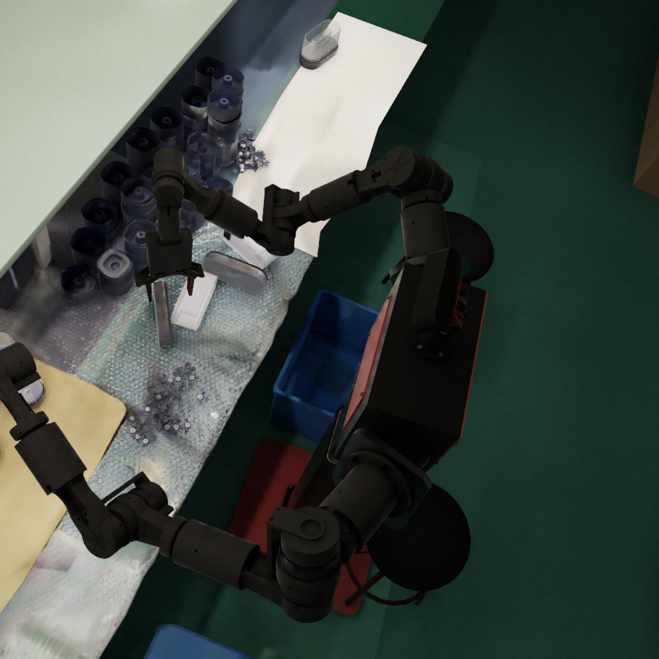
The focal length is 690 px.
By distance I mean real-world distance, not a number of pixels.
Euclidean point x=295, y=102–point x=280, y=406:
0.99 metres
depth at point x=282, y=537:
0.97 metres
point x=295, y=102 distance from viewpoint:
2.22 metres
range to point x=583, y=402:
2.77 metres
